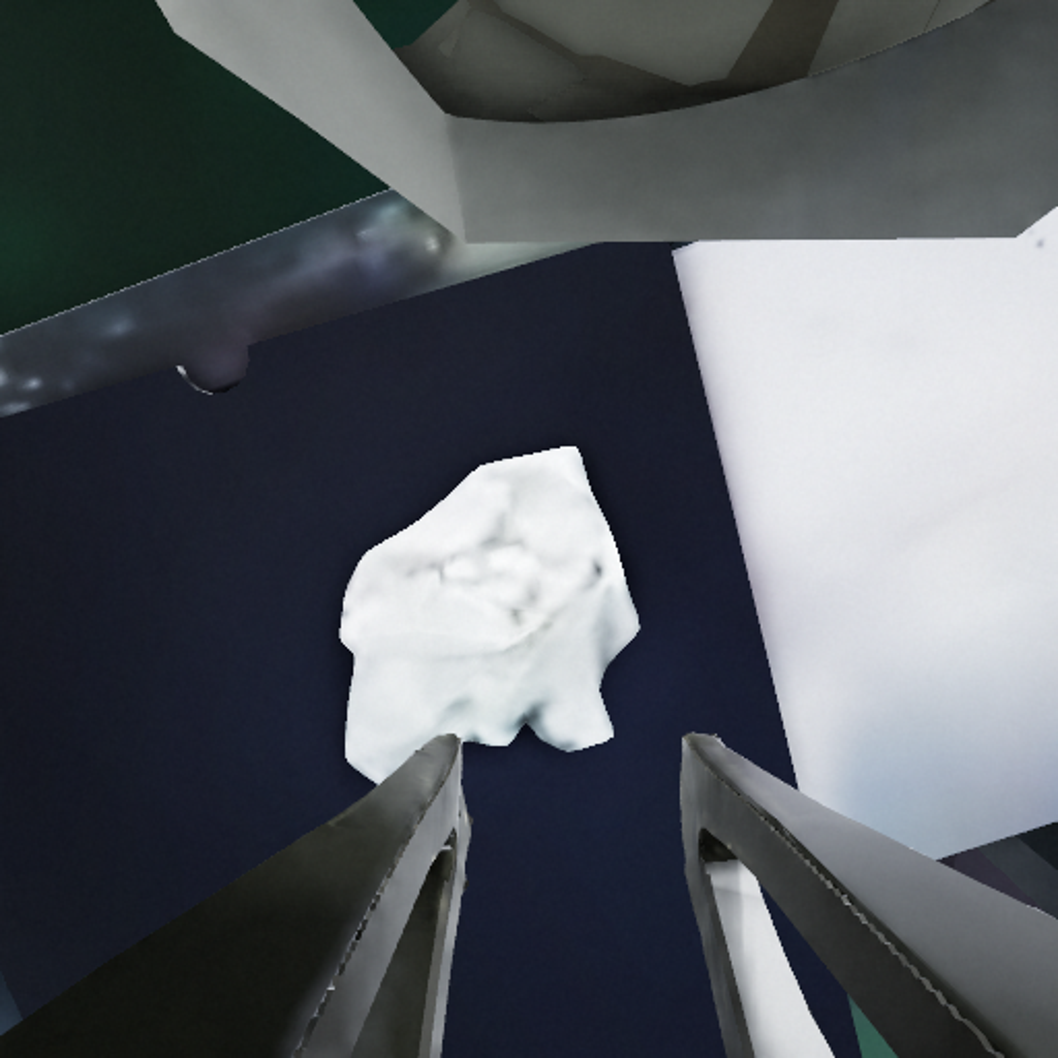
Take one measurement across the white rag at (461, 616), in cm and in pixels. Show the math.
True span ≈ 12.2 cm
Opposite edges: (341, 636), (628, 589)
Apparent span = √((628 − 341)² + (636 − 589)²) = 291 px
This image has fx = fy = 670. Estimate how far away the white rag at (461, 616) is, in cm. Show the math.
Distance = focal length × true span ÷ apparent span = 670 × 12.2 ÷ 291 = 28.1 cm
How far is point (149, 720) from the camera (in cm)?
29.4
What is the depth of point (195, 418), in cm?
27.5
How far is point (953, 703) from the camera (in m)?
0.299
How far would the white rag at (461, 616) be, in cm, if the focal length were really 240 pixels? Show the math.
Distance = focal length × true span ÷ apparent span = 240 × 12.2 ÷ 291 = 10.1 cm
